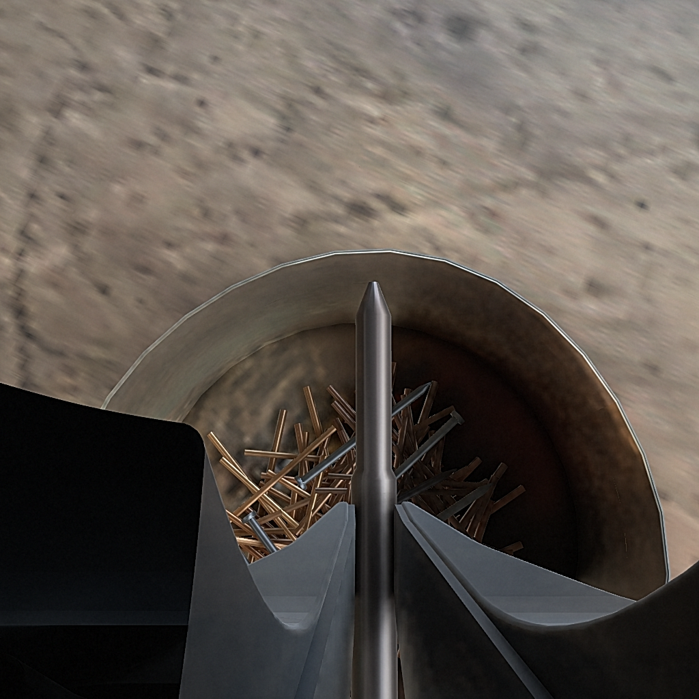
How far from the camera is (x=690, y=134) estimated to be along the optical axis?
0.667 feet

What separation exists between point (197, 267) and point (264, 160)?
0.035 metres

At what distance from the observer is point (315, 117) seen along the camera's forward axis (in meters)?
0.206

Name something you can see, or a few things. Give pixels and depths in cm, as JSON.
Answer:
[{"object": "nail", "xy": [315, 472], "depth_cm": 17.5}]

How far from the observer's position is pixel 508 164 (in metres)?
0.202

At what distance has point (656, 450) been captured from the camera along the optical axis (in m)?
0.185

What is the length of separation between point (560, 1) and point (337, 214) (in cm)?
9.0

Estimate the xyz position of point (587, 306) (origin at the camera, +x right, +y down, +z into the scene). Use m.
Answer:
(0.062, -0.011, 0.193)

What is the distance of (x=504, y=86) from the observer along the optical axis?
0.679ft

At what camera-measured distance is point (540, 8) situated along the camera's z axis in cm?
21.2

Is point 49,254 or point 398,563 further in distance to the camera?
point 49,254

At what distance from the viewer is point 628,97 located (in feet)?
0.676

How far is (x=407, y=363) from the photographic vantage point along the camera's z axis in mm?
190

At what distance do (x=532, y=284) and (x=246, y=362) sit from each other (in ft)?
0.252

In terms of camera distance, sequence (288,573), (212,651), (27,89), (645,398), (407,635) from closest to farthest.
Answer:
(212,651)
(288,573)
(407,635)
(645,398)
(27,89)

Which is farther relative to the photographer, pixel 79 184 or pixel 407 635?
pixel 79 184

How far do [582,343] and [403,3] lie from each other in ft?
0.357

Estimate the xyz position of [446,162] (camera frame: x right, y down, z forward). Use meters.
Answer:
(0.026, -0.051, 0.202)
